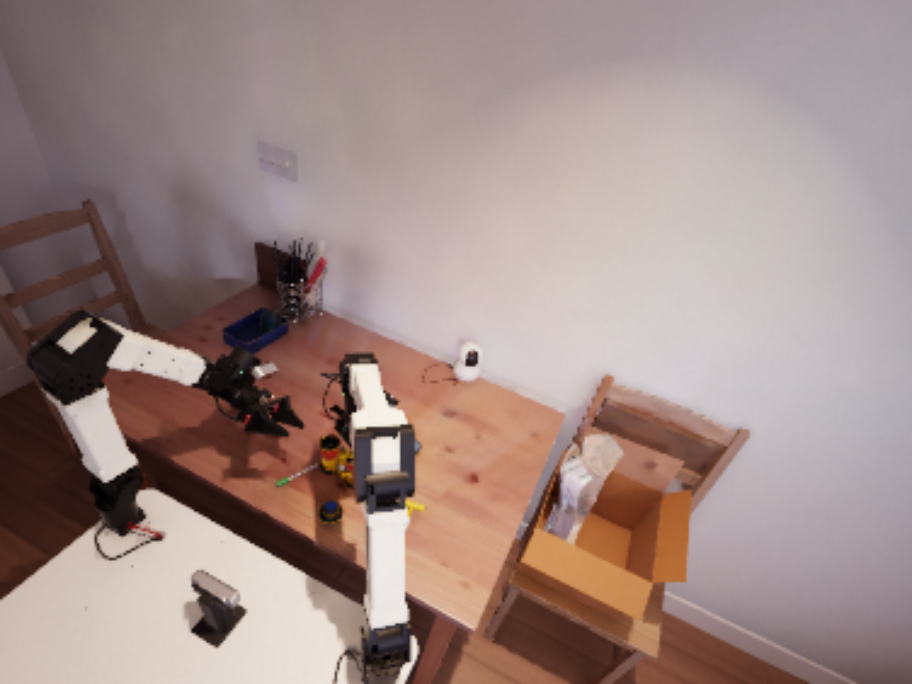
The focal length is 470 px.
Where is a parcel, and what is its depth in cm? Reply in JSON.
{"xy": [624, 498], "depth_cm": 146.0}
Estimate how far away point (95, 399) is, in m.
0.74
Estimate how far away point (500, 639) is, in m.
1.65
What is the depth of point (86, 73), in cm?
152.0
